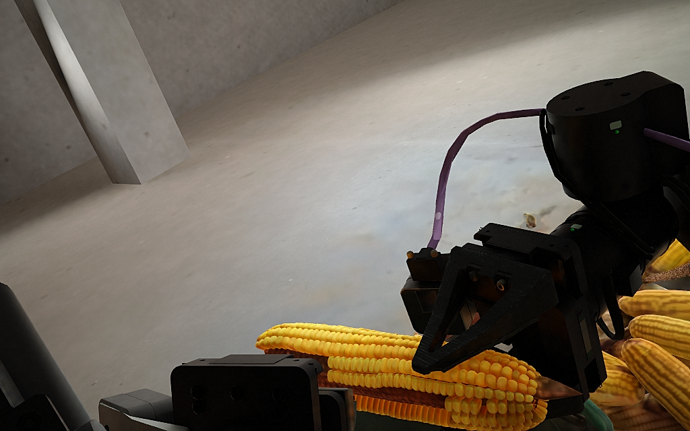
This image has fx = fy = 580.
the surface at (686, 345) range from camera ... 648 mm
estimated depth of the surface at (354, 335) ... 354 mm
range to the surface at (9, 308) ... 178 mm
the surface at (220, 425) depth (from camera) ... 233 mm
